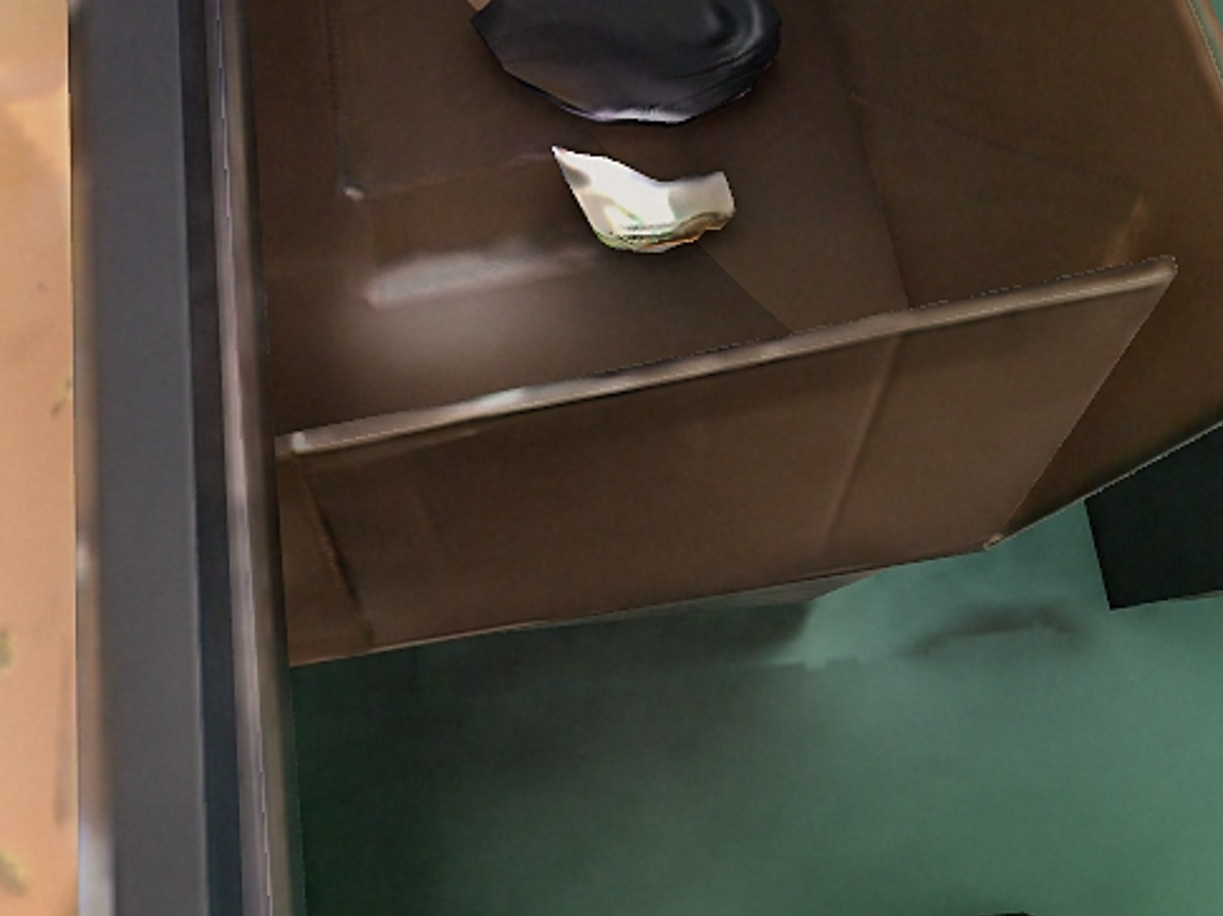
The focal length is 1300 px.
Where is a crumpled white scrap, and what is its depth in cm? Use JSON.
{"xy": [674, 220], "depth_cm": 47.5}
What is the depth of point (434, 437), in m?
0.324
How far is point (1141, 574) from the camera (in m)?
0.764
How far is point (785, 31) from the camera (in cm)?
52.4
